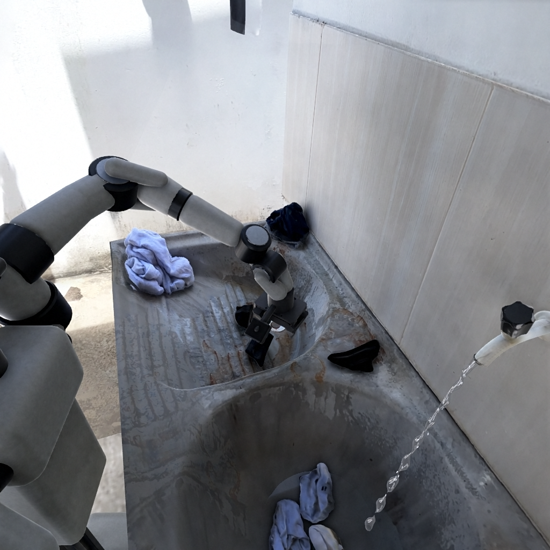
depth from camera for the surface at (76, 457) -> Approx. 68.2 cm
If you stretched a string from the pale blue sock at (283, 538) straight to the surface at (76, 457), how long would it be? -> Approx. 42.6 cm
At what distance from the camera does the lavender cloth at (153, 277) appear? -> Approx. 105.5 cm
